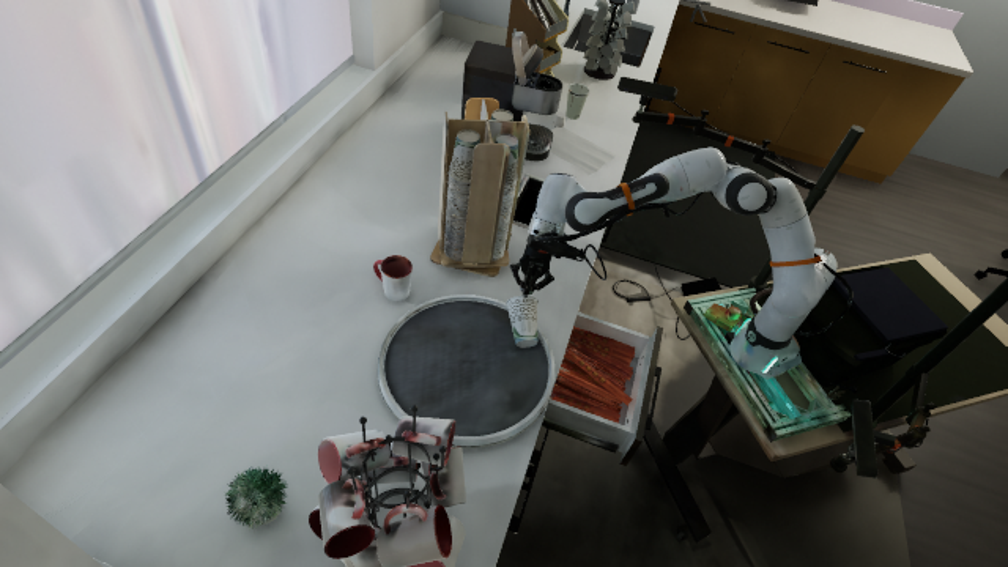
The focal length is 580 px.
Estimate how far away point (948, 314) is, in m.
2.110
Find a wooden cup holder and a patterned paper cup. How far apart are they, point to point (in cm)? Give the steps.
Wooden cup holder: at (492, 174), depth: about 151.1 cm
Patterned paper cup: at (518, 317), depth: about 155.0 cm
Difference across the image: about 38.2 cm
Depth difference = 155.0 - 151.1 = 3.9 cm
Distance = sqrt(difference across the image^2 + depth difference^2) = sqrt(38.2^2 + 3.9^2) = 38.4 cm
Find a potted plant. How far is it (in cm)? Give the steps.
Location: (259, 500)
Opposite edges: (256, 468), (256, 527)
Size in pixels = 527 - 468 = 59 px
Actual size: about 11.6 cm
Depth = focal length * actual size / size in pixels = 580 * 11.6 / 59 = 114.0 cm
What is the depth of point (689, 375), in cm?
268.8
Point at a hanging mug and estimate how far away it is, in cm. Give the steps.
Location: (336, 523)
Opposite edges: (337, 480), (352, 555)
Size in pixels = sqrt((352 - 337)^2 + (555 - 480)^2) = 76 px
Actual size: about 12.8 cm
Depth = focal length * actual size / size in pixels = 580 * 12.8 / 76 = 97.7 cm
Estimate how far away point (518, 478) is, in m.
1.354
